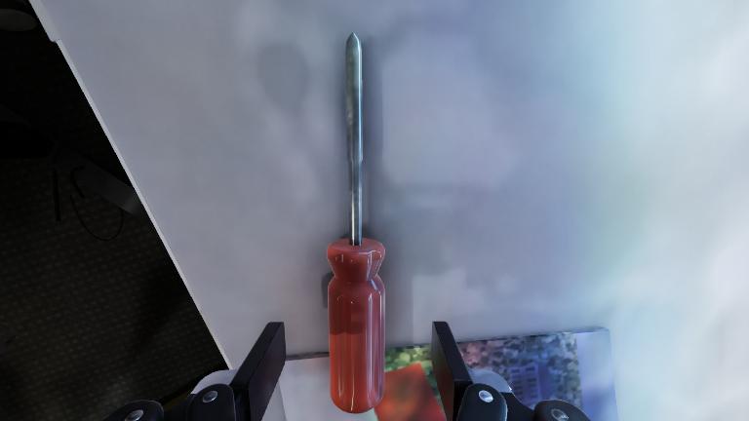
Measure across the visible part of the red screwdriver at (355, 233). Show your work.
True size ≈ 17.9 cm
Endpoints: (355, 34), (355, 414)
Size in pixels = 414 − 34 = 380 px
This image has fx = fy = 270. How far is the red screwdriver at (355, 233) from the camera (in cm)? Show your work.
Distance from the camera = focal length × true size / size in pixels = 270 × 17.9 / 380 = 12.7 cm
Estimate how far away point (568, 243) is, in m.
0.176
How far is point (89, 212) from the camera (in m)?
0.810
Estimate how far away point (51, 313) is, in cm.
84.6
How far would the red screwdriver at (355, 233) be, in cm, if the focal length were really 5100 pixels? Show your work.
Distance from the camera = focal length × true size / size in pixels = 5100 × 17.9 / 380 = 240.2 cm
